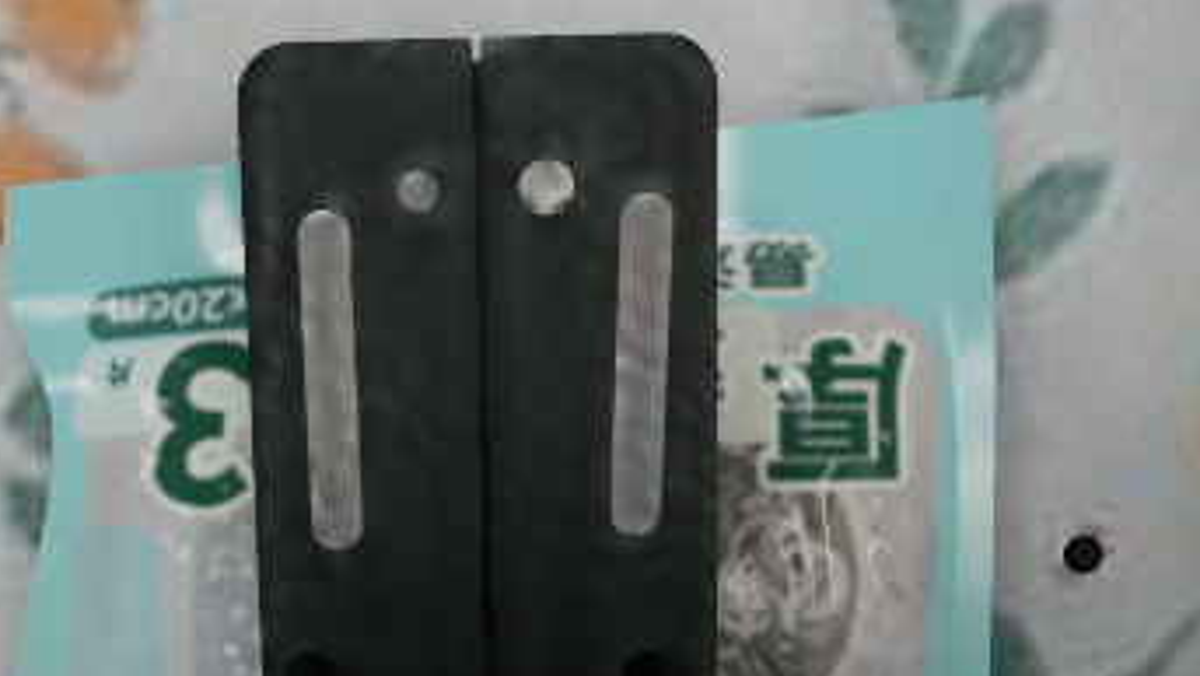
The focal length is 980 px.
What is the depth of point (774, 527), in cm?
14.5
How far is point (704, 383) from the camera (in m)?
0.126
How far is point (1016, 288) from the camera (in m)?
0.162
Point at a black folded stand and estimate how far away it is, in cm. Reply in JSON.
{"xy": [463, 390], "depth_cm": 12.7}
